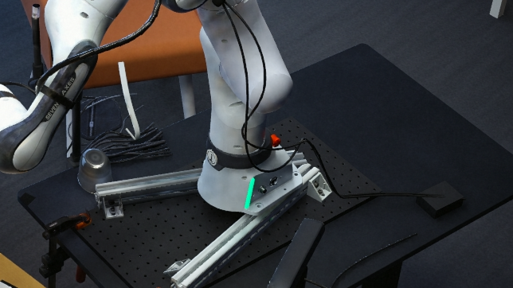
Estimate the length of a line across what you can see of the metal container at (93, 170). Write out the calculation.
True span ~ 7.2 cm
Edge pixels: (78, 173), (110, 168)
Span in the image = sqrt((110 - 78)**2 + (173 - 168)**2) = 32 px
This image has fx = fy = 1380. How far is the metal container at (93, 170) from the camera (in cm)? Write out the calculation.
Depth = focal length * true span / span in the image = 1380 * 7.2 / 32 = 310.5 cm
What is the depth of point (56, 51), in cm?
229.6
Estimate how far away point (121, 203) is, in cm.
284.6
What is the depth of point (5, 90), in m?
2.365
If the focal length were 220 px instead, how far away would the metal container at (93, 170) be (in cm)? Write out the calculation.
Depth = focal length * true span / span in the image = 220 * 7.2 / 32 = 49.5 cm
